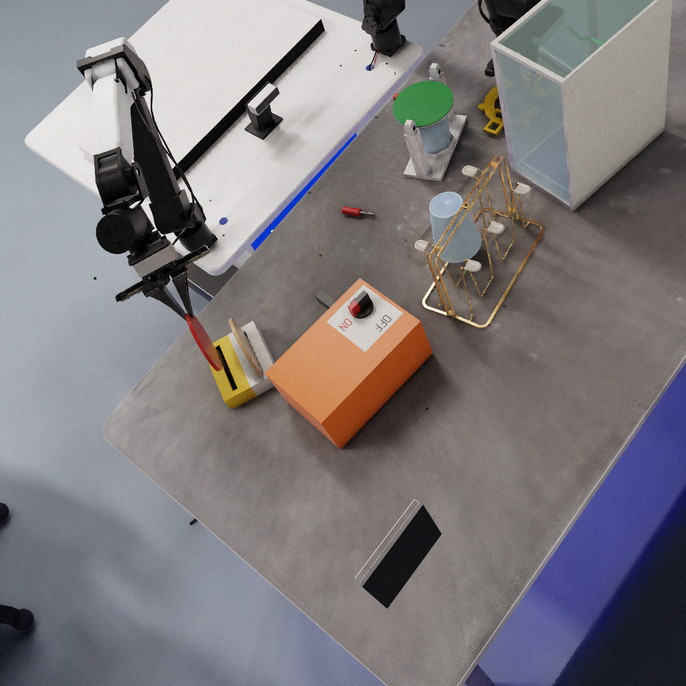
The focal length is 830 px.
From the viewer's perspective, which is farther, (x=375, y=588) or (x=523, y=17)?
(x=523, y=17)

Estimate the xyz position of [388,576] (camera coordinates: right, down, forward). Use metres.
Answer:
(0.040, 0.202, 0.728)

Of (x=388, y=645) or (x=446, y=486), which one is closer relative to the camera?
(x=388, y=645)

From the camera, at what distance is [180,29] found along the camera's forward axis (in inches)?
79.00

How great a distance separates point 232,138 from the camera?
178.2 centimetres

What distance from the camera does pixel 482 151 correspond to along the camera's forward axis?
157.9cm

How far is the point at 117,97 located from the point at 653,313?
92.5cm

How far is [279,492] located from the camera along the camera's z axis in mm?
1352

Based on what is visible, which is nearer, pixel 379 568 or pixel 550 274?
pixel 379 568

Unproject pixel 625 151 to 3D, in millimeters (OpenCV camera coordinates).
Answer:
(487, -331, 1444)

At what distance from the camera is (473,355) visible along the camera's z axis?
1376 mm

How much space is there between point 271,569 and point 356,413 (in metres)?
0.27

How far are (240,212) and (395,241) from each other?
1.134 ft

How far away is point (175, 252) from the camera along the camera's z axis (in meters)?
1.27

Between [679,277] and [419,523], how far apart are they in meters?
0.82

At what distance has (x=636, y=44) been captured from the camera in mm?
1263

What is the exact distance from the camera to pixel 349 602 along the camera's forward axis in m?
1.24
